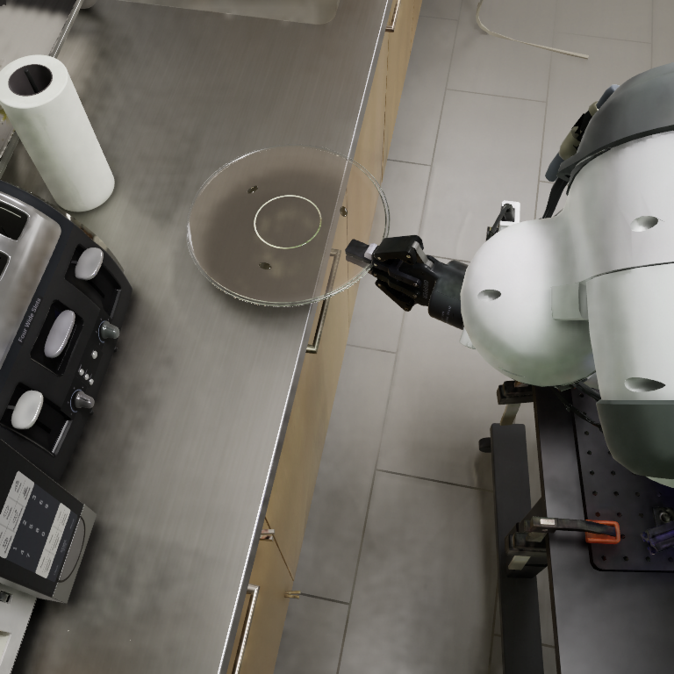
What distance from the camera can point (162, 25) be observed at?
118.0 centimetres

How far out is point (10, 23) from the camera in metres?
1.127

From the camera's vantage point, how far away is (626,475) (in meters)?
0.908

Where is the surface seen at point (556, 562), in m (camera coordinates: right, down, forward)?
(0.257, 0.263, 0.875)

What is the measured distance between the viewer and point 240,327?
92.8 centimetres

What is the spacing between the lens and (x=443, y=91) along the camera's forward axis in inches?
89.49

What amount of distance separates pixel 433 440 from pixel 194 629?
1.067m

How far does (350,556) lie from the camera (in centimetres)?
164.6

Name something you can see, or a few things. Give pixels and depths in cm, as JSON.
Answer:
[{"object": "glass turntable", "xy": [239, 217], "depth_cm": 97.6}, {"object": "white paper towel roll", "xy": [41, 125], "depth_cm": 86.8}]

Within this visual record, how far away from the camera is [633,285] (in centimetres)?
35.6

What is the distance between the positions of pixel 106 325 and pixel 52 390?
0.350 ft

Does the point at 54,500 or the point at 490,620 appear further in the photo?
the point at 490,620

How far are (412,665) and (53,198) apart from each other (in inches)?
45.12

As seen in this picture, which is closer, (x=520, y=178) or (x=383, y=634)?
(x=383, y=634)

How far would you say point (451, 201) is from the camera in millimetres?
2083

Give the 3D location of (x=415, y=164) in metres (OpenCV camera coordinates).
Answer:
(0.225, -0.494, 2.146)

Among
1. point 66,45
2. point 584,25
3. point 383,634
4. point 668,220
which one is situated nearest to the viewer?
point 668,220

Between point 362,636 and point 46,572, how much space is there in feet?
3.312
